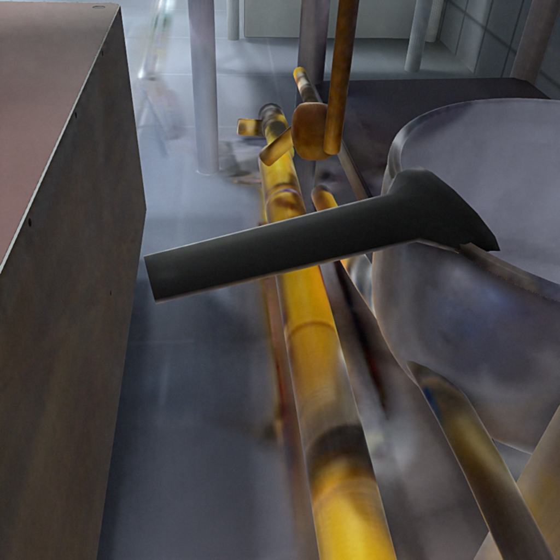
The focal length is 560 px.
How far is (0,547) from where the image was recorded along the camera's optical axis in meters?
0.229

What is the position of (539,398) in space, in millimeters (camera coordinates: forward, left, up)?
(273, -126, -58)

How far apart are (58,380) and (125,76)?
0.406m

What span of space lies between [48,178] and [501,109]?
1.036 feet

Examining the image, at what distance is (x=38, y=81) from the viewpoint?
1.356ft

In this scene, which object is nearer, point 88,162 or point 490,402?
point 490,402

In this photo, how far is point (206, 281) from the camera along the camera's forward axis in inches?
9.95

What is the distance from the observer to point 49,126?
0.355 metres

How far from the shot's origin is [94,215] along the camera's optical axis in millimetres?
430

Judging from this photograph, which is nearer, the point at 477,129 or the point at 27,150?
the point at 27,150

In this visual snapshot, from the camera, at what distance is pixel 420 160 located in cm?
40.8

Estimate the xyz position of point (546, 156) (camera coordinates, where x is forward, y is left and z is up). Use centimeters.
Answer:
(43.8, -20.9, 9.7)

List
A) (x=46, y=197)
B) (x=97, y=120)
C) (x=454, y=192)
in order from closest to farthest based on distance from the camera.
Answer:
(x=454, y=192), (x=46, y=197), (x=97, y=120)

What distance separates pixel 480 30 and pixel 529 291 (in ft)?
4.464

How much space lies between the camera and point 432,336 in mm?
301

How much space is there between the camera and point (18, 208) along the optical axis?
0.280 metres

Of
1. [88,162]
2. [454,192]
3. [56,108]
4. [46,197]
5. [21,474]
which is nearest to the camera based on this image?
[21,474]

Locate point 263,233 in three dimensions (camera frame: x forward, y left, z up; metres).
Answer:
(0.267, 0.008, 0.022)

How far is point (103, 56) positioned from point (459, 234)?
1.216 feet

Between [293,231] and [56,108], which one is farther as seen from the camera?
[56,108]

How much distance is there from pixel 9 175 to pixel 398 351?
244 millimetres

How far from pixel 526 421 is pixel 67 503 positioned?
26.0 cm

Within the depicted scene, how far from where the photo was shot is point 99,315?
432mm
